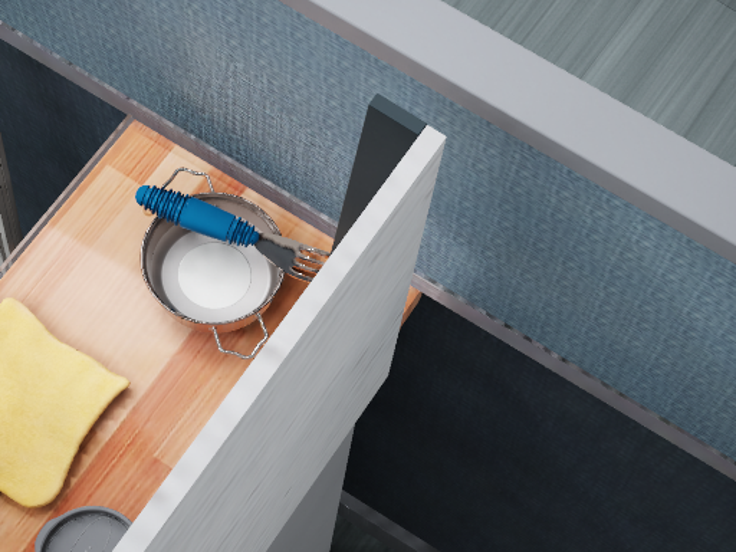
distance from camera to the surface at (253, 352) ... 1.03 m.
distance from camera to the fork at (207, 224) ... 1.04 m.
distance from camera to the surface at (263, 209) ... 1.10 m.
